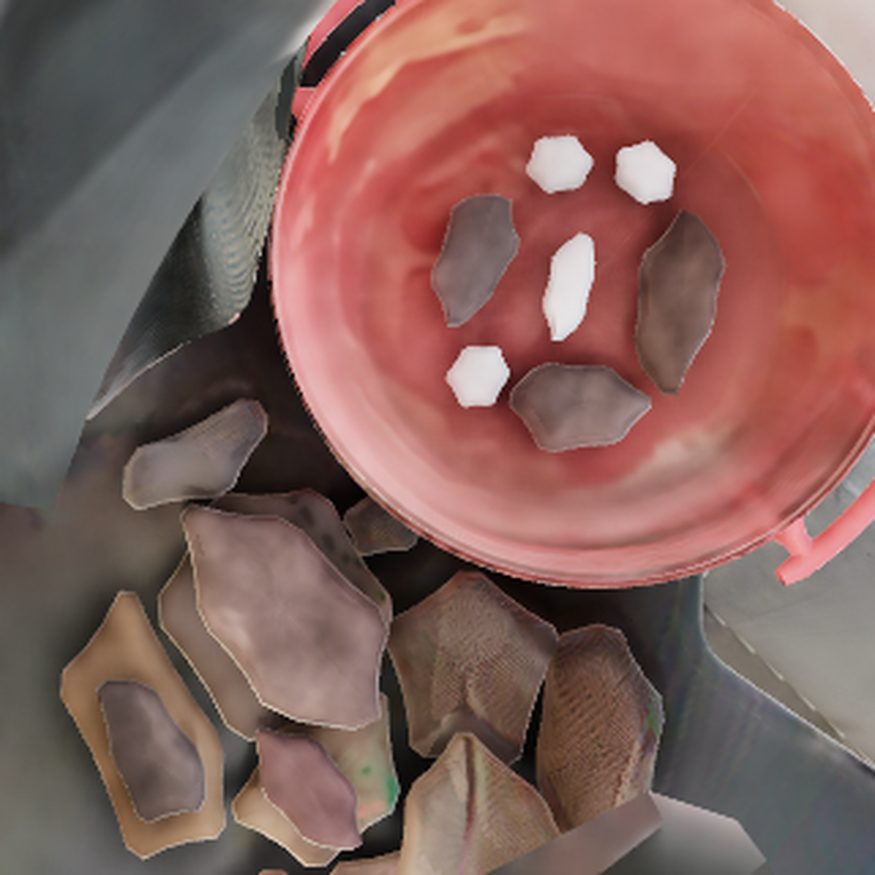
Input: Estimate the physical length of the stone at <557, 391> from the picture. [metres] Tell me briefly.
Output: Around 0.032 meters, longest side.
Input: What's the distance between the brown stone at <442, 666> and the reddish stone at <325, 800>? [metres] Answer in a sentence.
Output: My estimate is 0.040 meters.
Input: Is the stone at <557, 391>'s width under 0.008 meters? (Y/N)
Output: N.
